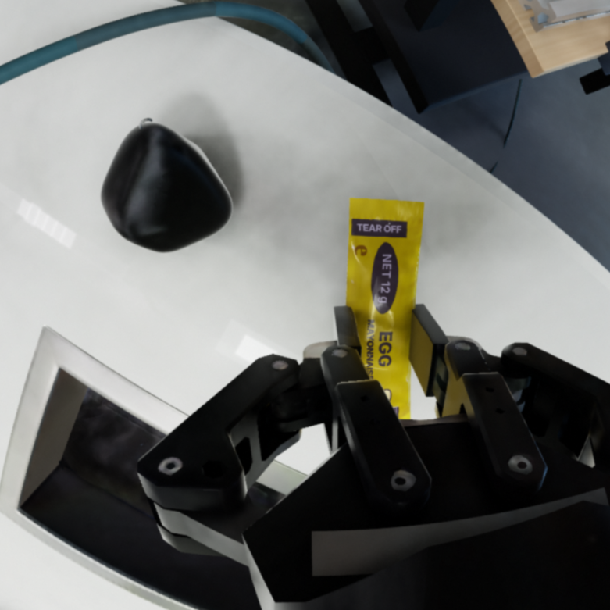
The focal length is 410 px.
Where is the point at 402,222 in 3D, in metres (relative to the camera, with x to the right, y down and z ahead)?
(0.037, -0.031, 0.151)

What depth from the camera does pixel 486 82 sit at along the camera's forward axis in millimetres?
833

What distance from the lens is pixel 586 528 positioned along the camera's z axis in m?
0.04

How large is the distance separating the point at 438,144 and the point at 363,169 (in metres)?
0.04

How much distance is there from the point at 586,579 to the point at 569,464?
57 mm

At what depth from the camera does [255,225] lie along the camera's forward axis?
0.667 ft

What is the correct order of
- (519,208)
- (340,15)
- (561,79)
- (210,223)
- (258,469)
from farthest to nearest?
(561,79) → (340,15) → (519,208) → (210,223) → (258,469)

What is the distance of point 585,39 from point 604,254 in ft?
3.63

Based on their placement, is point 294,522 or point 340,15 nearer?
point 294,522

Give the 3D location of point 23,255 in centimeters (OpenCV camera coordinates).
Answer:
(-16.6, -2.7, 20.4)

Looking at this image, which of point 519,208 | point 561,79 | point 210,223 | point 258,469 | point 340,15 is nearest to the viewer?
point 258,469

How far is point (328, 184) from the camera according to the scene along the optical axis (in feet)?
0.66

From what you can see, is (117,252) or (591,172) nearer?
(117,252)

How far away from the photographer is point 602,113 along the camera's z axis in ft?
3.32

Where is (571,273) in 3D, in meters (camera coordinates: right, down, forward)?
(0.158, -0.016, 0.211)

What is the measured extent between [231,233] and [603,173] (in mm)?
1373

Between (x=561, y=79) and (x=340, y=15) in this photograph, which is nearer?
(x=340, y=15)

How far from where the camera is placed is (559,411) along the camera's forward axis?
0.10 meters

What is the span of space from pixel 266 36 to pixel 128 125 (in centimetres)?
100.8

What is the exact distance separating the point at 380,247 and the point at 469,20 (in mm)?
1006

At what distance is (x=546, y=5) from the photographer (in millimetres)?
244

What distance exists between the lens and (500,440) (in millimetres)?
78

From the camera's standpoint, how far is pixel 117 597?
0.26m
